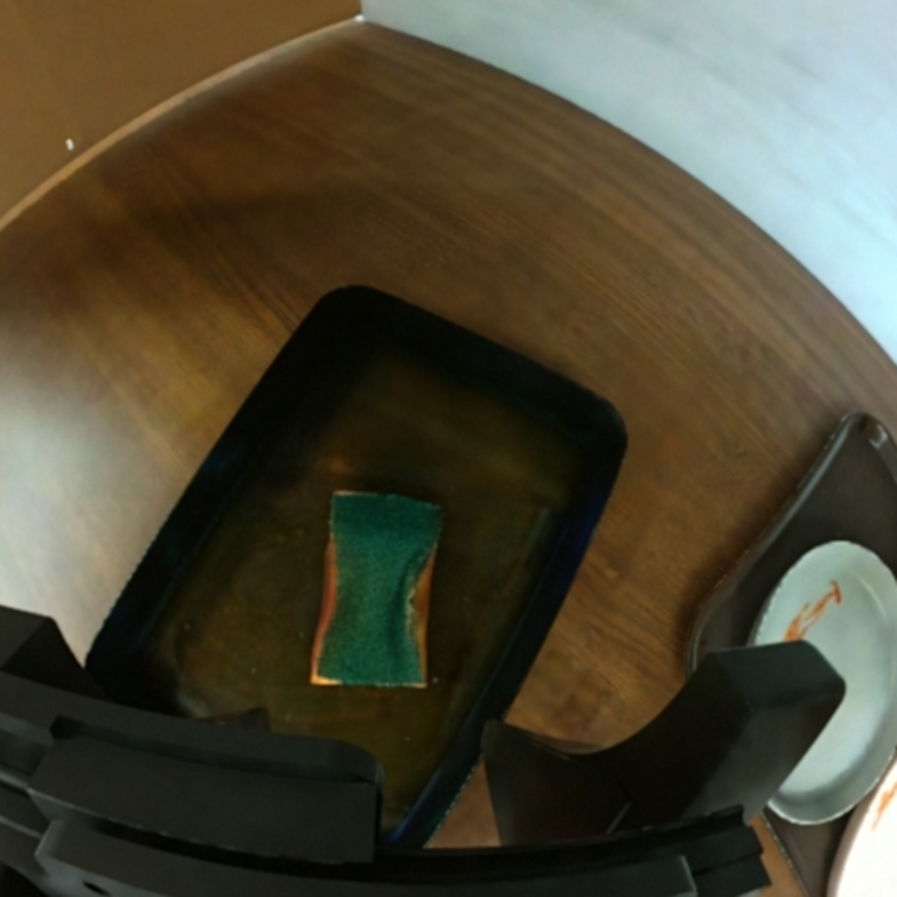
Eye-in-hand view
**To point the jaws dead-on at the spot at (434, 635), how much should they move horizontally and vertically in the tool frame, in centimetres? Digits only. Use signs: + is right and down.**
2.5, 3.9

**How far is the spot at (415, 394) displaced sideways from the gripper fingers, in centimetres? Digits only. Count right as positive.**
1.5

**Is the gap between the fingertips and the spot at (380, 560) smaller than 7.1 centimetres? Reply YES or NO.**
NO

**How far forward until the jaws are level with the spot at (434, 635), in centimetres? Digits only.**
9.4

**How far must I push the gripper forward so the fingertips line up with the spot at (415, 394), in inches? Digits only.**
7.1

